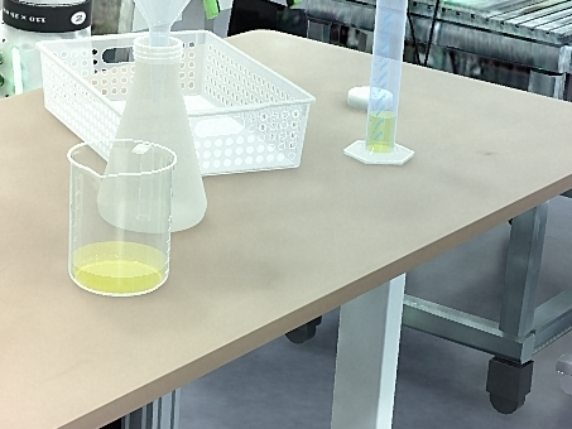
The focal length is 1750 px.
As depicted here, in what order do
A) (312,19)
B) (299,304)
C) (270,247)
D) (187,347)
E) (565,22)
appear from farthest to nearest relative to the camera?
(312,19)
(565,22)
(270,247)
(299,304)
(187,347)

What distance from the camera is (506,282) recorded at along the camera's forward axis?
324.1cm

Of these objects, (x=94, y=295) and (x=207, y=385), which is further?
(x=207, y=385)

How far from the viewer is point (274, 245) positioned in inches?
63.49

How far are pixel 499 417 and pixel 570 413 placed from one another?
146 millimetres

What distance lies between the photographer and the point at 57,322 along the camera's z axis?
4.657 feet

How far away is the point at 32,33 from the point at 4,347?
991 mm

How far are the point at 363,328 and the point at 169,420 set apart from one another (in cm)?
42.2

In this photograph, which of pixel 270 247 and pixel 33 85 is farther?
pixel 33 85

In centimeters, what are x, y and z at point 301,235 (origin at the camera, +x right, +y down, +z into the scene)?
(1.4, 2.0, 164.2)

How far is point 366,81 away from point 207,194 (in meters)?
0.485

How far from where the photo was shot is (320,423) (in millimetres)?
3272

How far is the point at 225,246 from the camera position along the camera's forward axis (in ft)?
5.255

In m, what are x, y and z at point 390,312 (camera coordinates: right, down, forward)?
(0.130, 0.122, 2.175)

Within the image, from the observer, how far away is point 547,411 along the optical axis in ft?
11.092

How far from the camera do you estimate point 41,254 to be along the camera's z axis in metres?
1.556

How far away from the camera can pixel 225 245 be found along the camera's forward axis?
1.605 m
